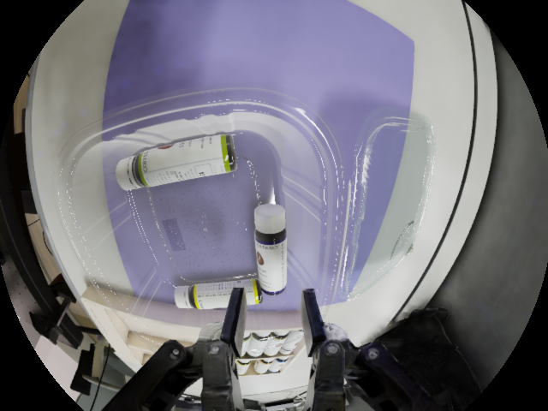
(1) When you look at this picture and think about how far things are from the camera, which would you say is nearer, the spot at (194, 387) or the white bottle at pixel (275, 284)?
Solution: white bottle at pixel (275, 284)
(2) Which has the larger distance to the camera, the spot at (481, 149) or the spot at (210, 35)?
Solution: spot at (481, 149)
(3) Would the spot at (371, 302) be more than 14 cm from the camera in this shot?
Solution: Yes.
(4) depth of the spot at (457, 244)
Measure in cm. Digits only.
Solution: 28.0
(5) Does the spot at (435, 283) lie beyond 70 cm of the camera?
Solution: No.
